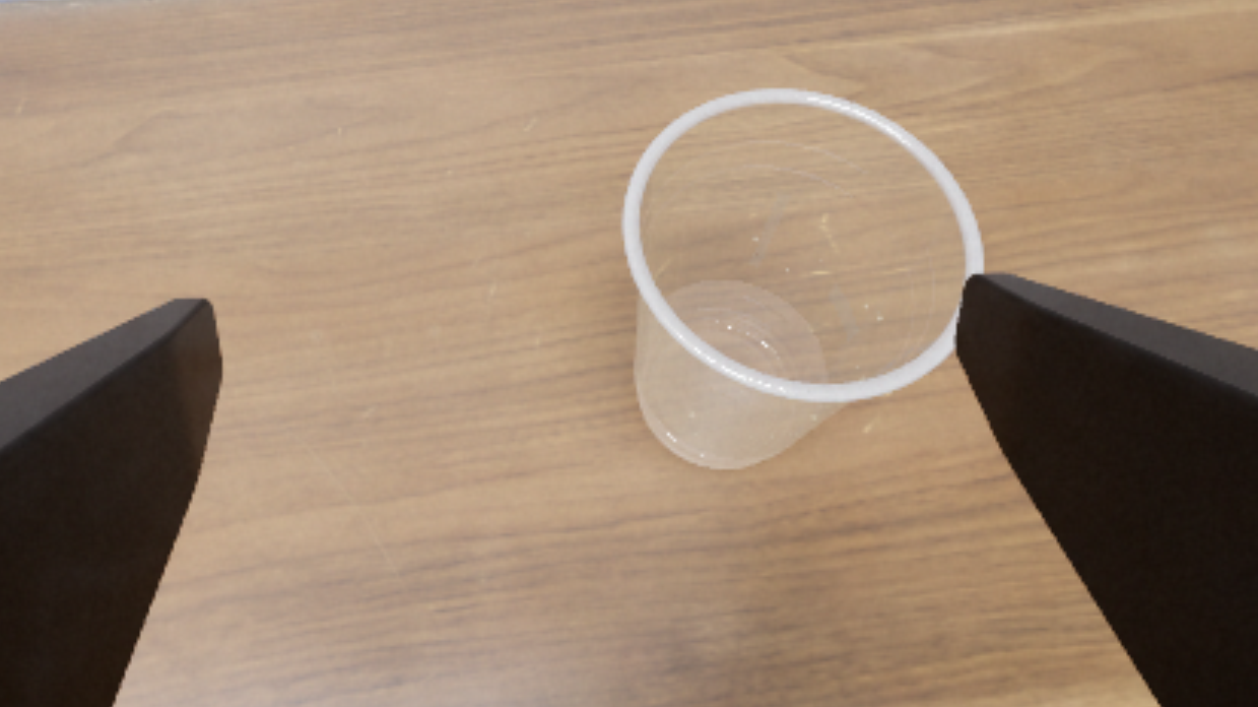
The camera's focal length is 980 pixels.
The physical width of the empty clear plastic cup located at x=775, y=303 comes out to 0.10 meters.
